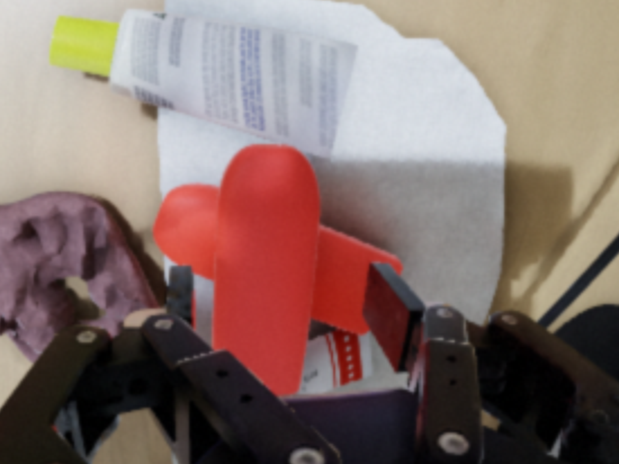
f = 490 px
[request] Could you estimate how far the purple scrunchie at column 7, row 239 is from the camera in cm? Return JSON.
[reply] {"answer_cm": 17.5}
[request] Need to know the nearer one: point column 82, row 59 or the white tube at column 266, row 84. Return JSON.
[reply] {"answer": "point column 82, row 59"}
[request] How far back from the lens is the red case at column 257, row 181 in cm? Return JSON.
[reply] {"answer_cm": 17.1}
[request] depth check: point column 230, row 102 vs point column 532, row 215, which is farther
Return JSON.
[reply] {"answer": "point column 532, row 215"}
